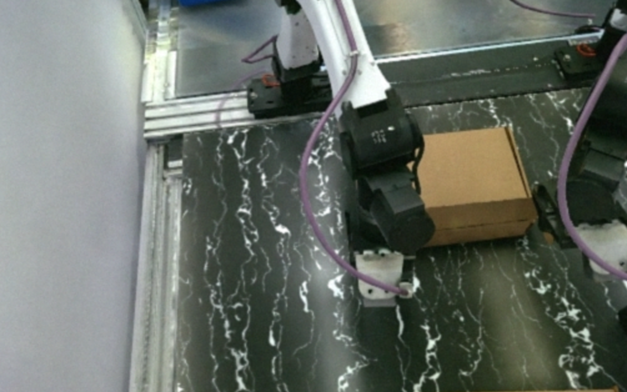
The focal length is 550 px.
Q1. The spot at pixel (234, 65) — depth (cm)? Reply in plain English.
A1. Roughly 115.6 centimeters from the viewpoint.

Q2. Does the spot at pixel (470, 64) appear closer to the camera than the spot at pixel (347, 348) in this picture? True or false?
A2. false

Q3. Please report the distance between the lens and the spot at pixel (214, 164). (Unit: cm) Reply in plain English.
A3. I'd say 103.2 centimeters.

